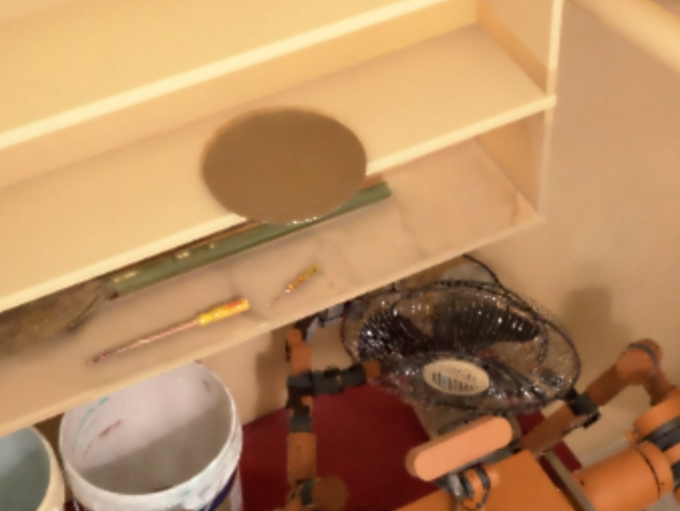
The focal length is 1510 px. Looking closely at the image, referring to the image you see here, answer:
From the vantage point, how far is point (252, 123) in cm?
247.9

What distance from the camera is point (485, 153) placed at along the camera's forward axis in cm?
282.9

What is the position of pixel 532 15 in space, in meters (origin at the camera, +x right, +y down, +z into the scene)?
(0.312, -0.391, 2.449)

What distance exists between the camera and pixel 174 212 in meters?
2.364

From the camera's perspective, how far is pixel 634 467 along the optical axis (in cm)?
235.7

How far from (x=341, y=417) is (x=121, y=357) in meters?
0.709

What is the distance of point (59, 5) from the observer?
223.7 centimetres

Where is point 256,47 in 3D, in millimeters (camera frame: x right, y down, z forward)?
(-116, -293, 2158)

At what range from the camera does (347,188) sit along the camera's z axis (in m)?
2.377

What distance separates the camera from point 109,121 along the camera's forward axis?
7.958ft

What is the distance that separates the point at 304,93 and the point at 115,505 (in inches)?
29.77

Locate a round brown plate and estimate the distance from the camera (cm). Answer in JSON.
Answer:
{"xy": [302, 174], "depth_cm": 240.8}

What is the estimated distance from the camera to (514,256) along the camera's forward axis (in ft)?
10.410
